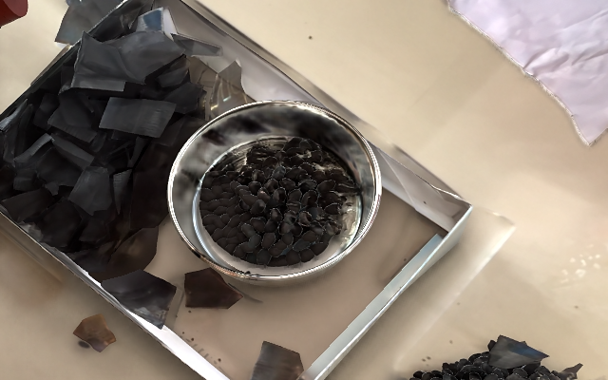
**I want to know how far the spot at pixel <596, 346> is from the camera. [feet] Answer in JSON.**
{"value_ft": 5.4}

**is the steel bowl near <184, 186> closer than 3 ft to the camera
Answer in JSON.**
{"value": false}

**How far is the spot at pixel <144, 70> from where the picture was taken? [feet] Answer in JSON.**
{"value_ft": 5.8}

**Let me check the distance from the steel bowl near <184, 186> to the spot at pixel <61, 354>. [feet] Answer in JSON.**
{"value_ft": 0.7}

**i need the depth for the spot at pixel <333, 2>
[feet] Answer in JSON.**
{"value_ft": 6.1}

